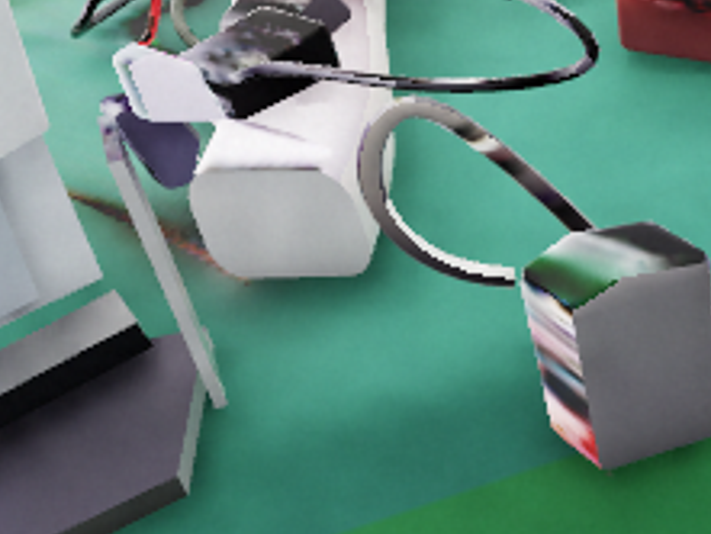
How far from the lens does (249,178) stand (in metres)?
0.458

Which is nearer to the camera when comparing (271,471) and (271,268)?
(271,471)

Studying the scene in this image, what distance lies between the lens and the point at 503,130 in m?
0.518

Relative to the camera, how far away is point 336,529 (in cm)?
40.0

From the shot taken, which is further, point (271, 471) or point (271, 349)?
point (271, 349)

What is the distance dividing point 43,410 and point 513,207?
17.5 centimetres

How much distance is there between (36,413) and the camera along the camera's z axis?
0.445 metres

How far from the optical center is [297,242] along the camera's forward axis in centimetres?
47.2

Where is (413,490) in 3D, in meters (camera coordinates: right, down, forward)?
(0.017, 0.067, 0.404)

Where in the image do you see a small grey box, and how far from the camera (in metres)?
(657,294), 0.344 metres

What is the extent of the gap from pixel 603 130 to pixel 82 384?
211 mm

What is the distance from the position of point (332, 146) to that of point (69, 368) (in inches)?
4.40

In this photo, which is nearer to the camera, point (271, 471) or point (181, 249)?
point (271, 471)

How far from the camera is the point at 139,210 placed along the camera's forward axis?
367 millimetres

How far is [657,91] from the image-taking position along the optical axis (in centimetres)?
51.6

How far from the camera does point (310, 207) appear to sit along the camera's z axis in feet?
1.507

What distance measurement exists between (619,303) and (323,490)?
119 mm

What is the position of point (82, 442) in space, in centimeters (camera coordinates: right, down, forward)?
(-8.5, 5.5, 43.1)
